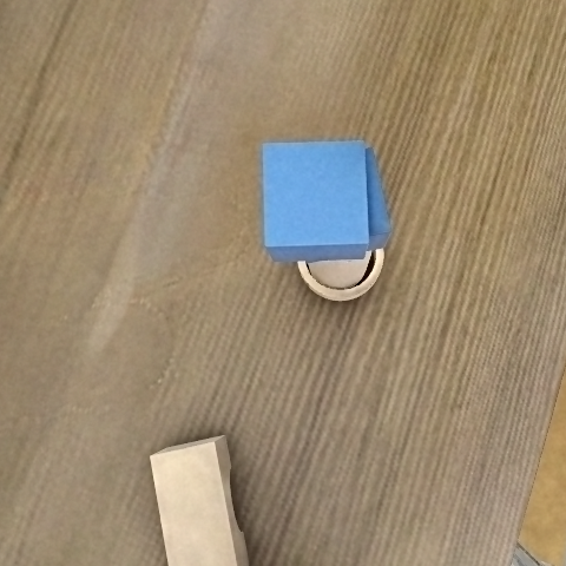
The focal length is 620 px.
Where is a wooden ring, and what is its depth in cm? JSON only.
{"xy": [377, 258], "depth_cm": 30.5}
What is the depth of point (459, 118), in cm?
33.2
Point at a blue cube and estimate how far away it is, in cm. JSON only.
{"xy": [328, 188], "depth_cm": 17.7}
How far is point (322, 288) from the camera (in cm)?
30.3
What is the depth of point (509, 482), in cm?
30.8
